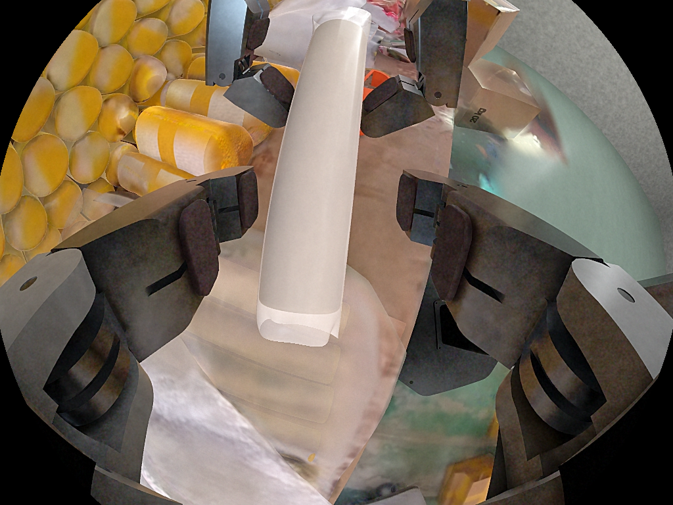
Q: Estimate, in the real 3D scene, the distance from the surface at (188, 92) to the surface at (411, 212). Measure in inches. Round it. Digits only.
A: 17
Q: Estimate, in the real 3D scene, the distance from the surface at (209, 123) to the surface at (204, 75). Measure in inches. Round it. Digits only.
A: 8
Q: Estimate, in the real 3D scene, the distance from the surface at (159, 77) to the surface at (133, 82). Measure in inches. Round it. Digits only.
A: 2
Q: Is the separation between the surface at (137, 161) and the camera under 6 inches? (Y/N)
A: N
Q: Looking at this photo, what's the depth of the surface at (204, 75)? Measure in inches. Round it. Digits only.
A: 12
Q: Depth estimate for the surface at (209, 123), please. Measure in inches. Round it. Digits only.
A: 10
Q: How far away from the viewer does the surface at (411, 212) sit? Measure in inches. Round it. Digits only.
A: 5
Q: Could you figure out which of the surface at (159, 77) and the surface at (133, 82) is farther away?
A: surface at (159, 77)
